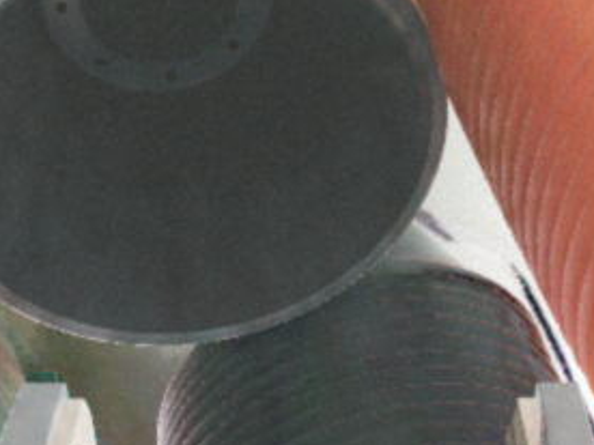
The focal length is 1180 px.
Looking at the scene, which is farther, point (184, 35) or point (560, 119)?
point (184, 35)

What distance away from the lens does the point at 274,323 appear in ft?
2.512

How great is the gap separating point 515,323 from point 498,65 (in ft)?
0.991

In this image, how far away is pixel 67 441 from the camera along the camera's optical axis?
11.3cm

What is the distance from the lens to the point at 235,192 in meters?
0.817

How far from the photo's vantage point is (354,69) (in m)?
0.762

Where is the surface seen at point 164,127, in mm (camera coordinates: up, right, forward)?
(68, -94, 850)

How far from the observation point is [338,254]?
0.759 m

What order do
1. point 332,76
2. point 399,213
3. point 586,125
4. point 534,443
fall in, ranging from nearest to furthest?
point 534,443 < point 586,125 < point 399,213 < point 332,76

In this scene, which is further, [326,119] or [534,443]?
[326,119]

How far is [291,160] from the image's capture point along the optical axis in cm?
80.9

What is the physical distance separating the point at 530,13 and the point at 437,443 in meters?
0.268

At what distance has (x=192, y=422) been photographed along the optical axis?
770 millimetres

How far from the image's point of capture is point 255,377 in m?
0.749

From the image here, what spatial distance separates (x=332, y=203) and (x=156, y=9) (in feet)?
0.591

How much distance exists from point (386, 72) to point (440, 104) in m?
0.056

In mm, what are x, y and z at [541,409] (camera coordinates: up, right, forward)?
(-18, 23, 113)

